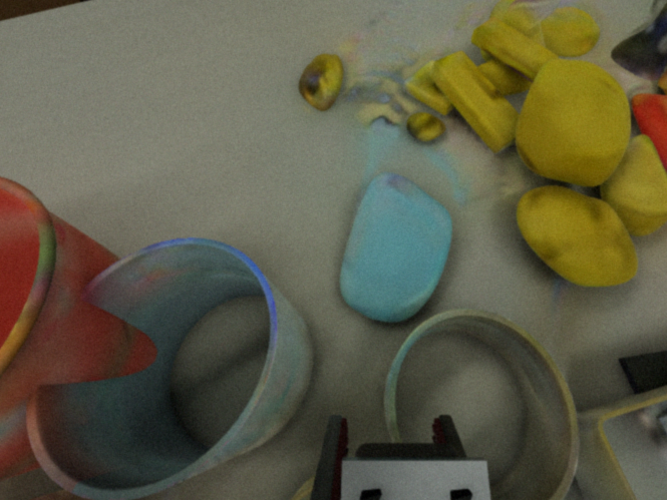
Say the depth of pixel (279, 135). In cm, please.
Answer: Depth: 31.1cm.
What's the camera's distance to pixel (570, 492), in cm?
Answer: Depth: 19.4cm.
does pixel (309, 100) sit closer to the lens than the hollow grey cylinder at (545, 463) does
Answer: No
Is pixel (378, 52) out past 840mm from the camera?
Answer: No
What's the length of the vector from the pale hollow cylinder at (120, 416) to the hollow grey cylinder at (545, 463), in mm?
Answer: Roughly 209mm in a straight line.
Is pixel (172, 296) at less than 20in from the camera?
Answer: Yes
